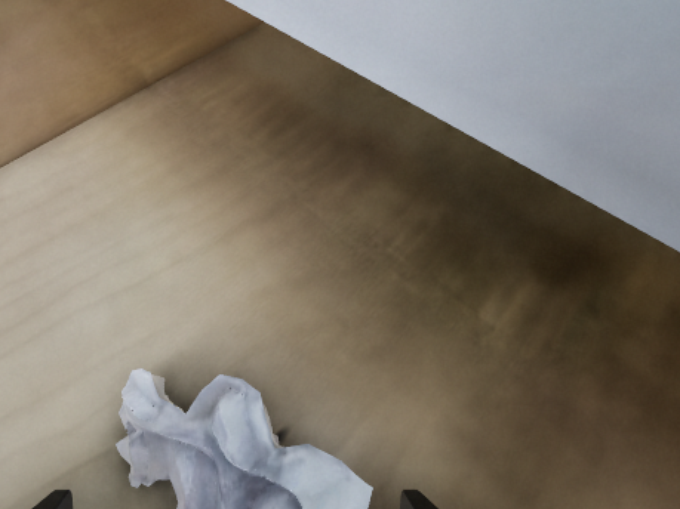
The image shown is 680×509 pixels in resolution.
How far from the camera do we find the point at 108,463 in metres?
0.12

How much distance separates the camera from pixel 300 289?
0.543ft

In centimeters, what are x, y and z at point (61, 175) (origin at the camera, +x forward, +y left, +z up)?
(16.1, 16.0, 4.5)

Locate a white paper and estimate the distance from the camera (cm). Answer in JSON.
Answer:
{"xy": [242, 483], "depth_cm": 10.3}

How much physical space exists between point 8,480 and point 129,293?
7.9cm

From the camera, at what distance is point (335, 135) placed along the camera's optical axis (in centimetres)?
21.5

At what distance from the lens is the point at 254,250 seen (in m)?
0.17

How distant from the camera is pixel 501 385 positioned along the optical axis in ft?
0.55

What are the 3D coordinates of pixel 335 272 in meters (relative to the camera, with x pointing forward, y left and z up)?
(0.174, 0.007, -0.008)

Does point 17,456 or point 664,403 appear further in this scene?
point 664,403

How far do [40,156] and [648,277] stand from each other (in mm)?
323

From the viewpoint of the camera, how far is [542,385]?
0.565 feet

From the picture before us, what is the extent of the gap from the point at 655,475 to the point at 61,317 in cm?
24.0

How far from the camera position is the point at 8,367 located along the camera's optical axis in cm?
11.9

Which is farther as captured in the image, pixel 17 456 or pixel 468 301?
pixel 468 301

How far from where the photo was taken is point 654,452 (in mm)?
171

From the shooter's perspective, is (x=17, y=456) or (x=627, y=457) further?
(x=627, y=457)

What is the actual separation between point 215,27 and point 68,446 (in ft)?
0.85
